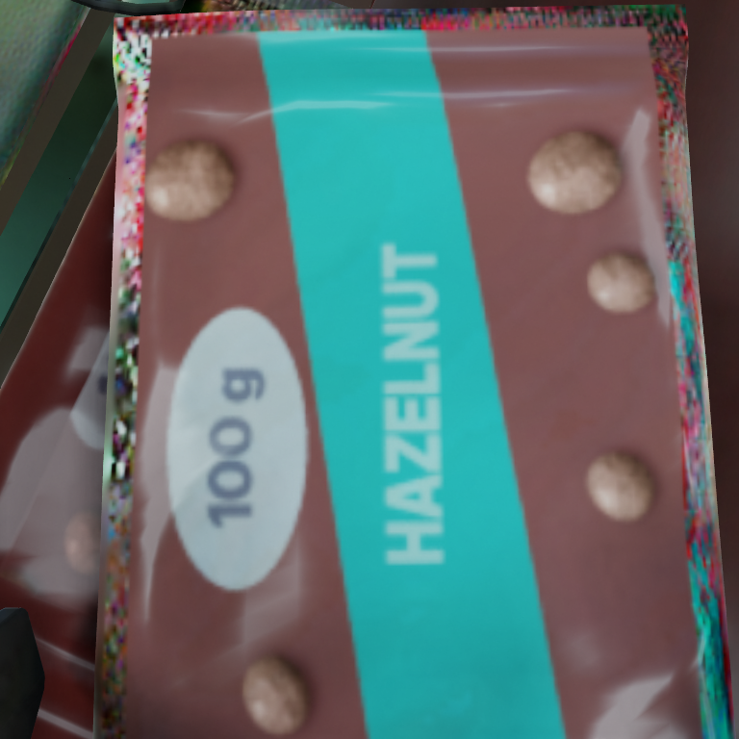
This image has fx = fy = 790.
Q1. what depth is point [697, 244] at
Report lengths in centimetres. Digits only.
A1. 25.8

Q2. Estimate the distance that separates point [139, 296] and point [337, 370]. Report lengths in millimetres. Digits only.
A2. 30

